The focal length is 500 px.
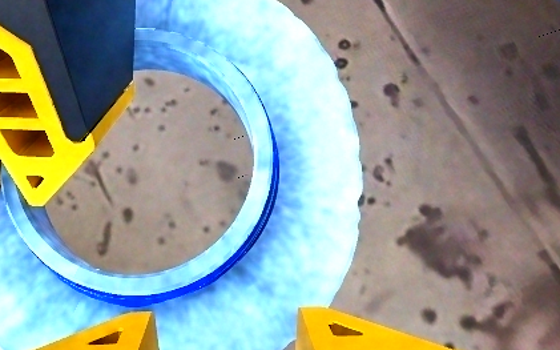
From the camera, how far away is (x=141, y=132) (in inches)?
11.86

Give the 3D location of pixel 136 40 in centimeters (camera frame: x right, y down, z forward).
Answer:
(-4.2, -3.9, 14.4)

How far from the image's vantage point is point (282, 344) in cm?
14.3

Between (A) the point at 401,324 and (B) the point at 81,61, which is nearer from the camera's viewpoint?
(B) the point at 81,61

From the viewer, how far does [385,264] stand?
28.4 cm

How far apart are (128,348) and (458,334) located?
0.24 meters

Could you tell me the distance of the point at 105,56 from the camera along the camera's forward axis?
115 mm

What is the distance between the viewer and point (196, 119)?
1.002 feet

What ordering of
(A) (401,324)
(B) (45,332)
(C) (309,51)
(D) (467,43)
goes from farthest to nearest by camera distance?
(D) (467,43), (A) (401,324), (C) (309,51), (B) (45,332)

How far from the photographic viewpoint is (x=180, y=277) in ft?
0.42

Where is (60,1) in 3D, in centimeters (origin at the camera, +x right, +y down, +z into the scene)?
(-4.0, -3.1, 8.8)

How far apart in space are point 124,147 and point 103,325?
232mm

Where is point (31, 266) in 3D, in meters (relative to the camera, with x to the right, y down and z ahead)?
(-0.074, 0.027, 0.141)

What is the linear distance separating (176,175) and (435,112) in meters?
0.16

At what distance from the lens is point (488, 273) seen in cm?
28.5

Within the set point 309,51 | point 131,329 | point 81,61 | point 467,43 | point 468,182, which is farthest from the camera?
point 467,43

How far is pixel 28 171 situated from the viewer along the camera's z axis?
11.7 cm

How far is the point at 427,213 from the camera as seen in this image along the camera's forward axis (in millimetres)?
294

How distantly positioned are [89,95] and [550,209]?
27.4 cm

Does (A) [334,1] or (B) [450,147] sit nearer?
(B) [450,147]

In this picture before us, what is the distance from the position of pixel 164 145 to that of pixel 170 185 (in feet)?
0.09

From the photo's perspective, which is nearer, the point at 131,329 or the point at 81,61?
the point at 131,329

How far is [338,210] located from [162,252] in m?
0.15
